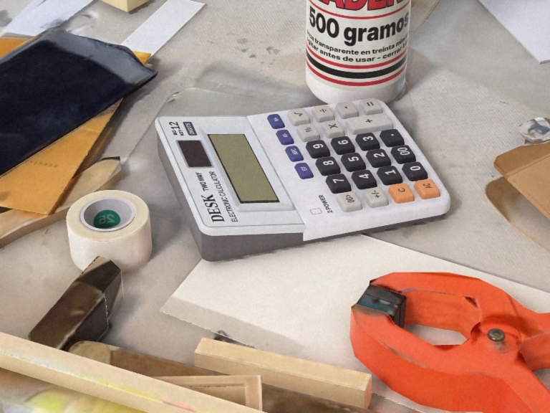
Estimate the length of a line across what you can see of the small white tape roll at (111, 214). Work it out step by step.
Real size ≈ 4.1 cm
Opposite edges: (68, 235), (150, 229)
Size in the image = √((150 - 68)² + (235 - 229)²) = 82 px
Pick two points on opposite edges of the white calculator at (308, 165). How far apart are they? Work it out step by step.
Real size ≈ 14.2 cm
Opposite edges: (174, 191), (416, 145)
Size in the image = √((416 - 174)² + (191 - 145)²) = 246 px
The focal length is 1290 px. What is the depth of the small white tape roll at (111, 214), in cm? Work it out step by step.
Distance = focal length · real size / size in the image = 1290 · 4.1 / 82 = 64.5 cm
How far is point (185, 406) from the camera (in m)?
0.446
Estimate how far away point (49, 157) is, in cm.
72.1
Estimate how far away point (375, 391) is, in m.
0.589
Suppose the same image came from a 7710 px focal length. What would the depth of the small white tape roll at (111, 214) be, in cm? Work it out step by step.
Distance = focal length · real size / size in the image = 7710 · 4.1 / 82 = 385.5 cm
